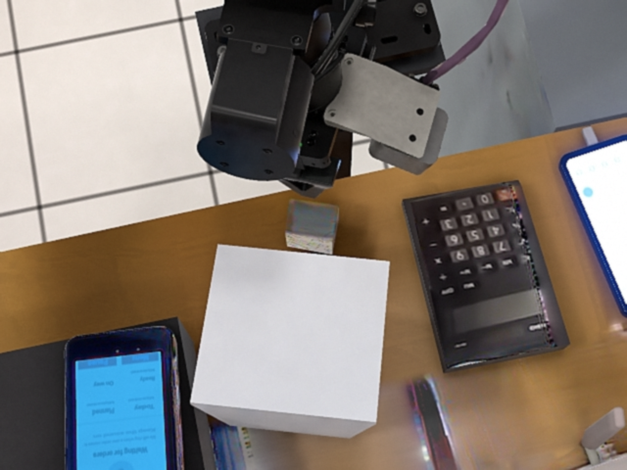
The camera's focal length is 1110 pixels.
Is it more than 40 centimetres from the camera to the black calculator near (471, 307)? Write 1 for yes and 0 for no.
1
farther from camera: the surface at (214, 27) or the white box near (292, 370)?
the surface at (214, 27)
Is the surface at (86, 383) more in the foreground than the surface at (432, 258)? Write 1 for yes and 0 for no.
1
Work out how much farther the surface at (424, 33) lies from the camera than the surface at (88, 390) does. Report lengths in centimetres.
about 16.8 centimetres
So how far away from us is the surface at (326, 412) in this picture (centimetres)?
about 76.0 centimetres
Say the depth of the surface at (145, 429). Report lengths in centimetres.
about 78.9 centimetres
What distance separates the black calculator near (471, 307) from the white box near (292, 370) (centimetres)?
about 20.9 centimetres
